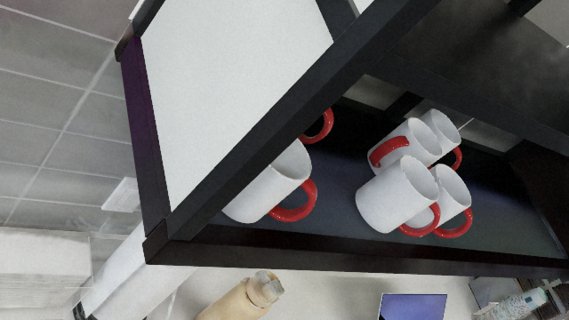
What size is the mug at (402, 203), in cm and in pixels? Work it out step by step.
Actual span ≈ 11.9 cm
Edge pixels: (372, 227), (434, 179)
Apparent span = sqrt((434 - 372)^2 + (227 - 179)^2) = 78 px
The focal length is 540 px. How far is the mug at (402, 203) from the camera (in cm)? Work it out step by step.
Distance = focal length * actual span / apparent span = 540 * 11.9 / 78 = 82.4 cm
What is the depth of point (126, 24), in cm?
72.7
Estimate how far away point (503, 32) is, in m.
0.74
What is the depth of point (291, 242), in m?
0.67
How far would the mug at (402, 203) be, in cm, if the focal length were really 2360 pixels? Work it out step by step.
Distance = focal length * actual span / apparent span = 2360 * 11.9 / 78 = 360.1 cm
